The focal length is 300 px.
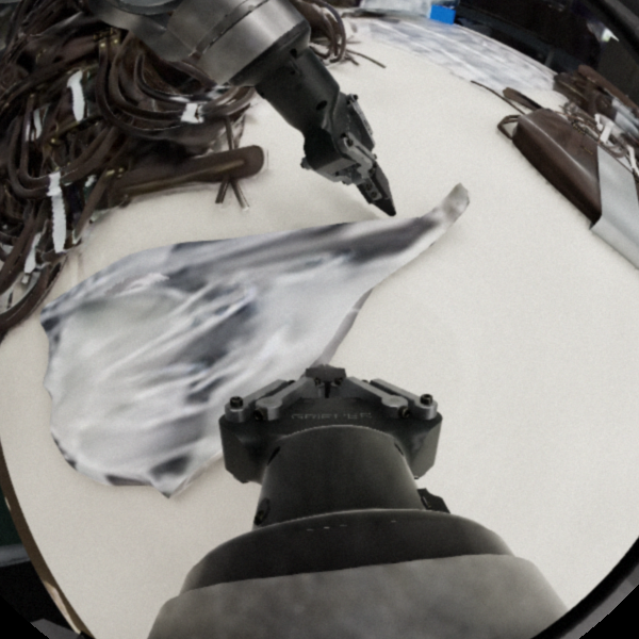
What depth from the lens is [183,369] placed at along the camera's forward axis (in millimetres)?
222

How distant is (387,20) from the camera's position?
676 mm

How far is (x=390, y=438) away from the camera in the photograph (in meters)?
0.093

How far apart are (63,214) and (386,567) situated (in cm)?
39.0

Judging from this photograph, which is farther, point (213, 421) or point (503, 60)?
point (503, 60)

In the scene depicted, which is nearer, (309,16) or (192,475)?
(192,475)

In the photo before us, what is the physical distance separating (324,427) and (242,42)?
19.0cm

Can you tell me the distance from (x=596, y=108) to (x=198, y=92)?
3.475ft

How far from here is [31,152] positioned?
0.835 feet

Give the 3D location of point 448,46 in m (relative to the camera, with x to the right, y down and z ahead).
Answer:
(0.412, -0.825, 0.592)

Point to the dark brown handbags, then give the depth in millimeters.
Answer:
(114, 92), 235 millimeters

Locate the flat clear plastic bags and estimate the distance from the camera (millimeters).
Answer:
(459, 45), 619 millimeters

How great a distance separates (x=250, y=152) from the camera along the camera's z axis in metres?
0.310

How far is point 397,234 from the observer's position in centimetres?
27.1

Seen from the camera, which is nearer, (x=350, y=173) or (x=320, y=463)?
(x=320, y=463)

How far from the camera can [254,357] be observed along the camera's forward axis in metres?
0.222

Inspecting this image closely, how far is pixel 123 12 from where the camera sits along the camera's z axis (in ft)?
0.284

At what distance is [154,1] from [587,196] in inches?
21.33

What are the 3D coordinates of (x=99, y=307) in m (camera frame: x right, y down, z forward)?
(-0.204, -0.006, 0.229)
